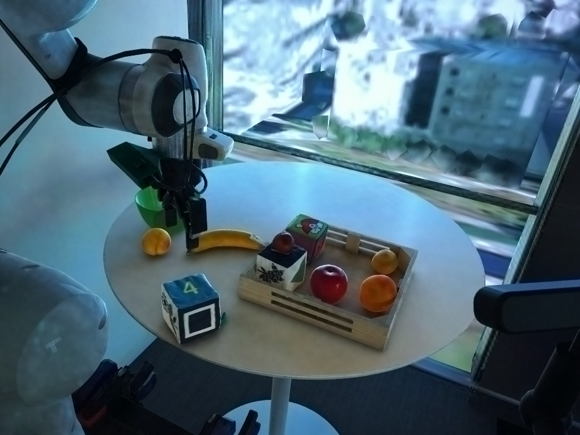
**Question:** Looking at the small round fruit at (386, 260), how wide is it? No need to be exact.
**Answer:** 6cm.

**Question:** What width must the gripper clear to close on the orange fruit at (385, 294)? No need to be exact.
**Answer:** 7cm.

**Question:** Which sits in front relative to the camera, the block at (182, 315) or the yellow orange fruit at (156, 238)?
**Answer:** The block.

**Question:** The yellow orange fruit at (156, 238): how wide? No need to be exact.
**Answer:** 6cm.

